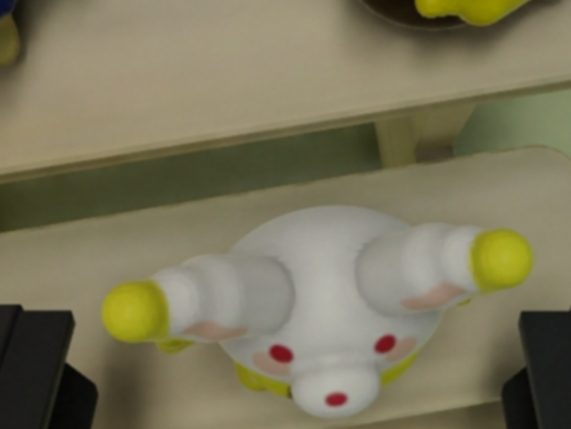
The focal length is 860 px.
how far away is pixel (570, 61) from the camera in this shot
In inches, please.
Around 5.2 in.
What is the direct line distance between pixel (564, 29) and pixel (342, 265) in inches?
Around 2.0 in.
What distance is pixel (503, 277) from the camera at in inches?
Around 4.1 in.
